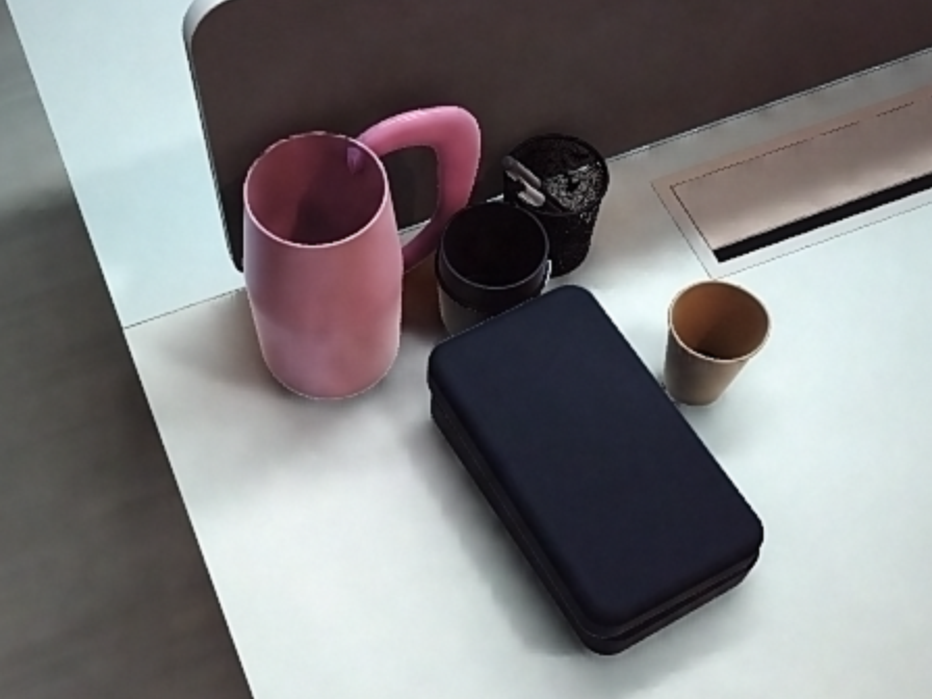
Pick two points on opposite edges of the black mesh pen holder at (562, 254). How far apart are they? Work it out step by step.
Real span ≈ 10.3 cm
Opposite edges: (530, 139), (590, 241)
Span in pixels = √((590 - 530)² + (241 - 139)²) = 118 px
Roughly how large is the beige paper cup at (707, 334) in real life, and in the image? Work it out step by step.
Real span ≈ 10.2 cm
Opposite edges: (665, 384), (746, 289)
Span in pixels = √((746 - 665)² + (384 - 289)²) = 125 px
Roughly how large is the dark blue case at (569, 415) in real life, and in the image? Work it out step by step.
Real span ≈ 26.2 cm
Opposite edges: (504, 312), (686, 598)
Span in pixels = √((686 - 504)² + (598 - 312)²) = 339 px
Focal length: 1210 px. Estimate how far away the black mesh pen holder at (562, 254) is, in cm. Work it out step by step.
Depth = focal length · real span / span in pixels = 1210 · 10.3 / 118 = 105.6 cm
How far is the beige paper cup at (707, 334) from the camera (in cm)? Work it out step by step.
Depth = focal length · real span / span in pixels = 1210 · 10.2 / 125 = 98.7 cm
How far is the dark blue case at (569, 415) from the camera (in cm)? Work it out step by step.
Depth = focal length · real span / span in pixels = 1210 · 26.2 / 339 = 93.5 cm
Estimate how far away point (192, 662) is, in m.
1.704
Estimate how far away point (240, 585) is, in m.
0.963
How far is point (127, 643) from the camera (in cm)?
172.1
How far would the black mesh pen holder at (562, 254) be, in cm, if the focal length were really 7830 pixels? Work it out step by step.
Depth = focal length · real span / span in pixels = 7830 · 10.3 / 118 = 683.5 cm
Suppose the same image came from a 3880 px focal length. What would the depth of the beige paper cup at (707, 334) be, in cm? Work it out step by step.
Depth = focal length · real span / span in pixels = 3880 · 10.2 / 125 = 316.6 cm
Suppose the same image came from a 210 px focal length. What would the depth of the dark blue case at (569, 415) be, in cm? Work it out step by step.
Depth = focal length · real span / span in pixels = 210 · 26.2 / 339 = 16.2 cm
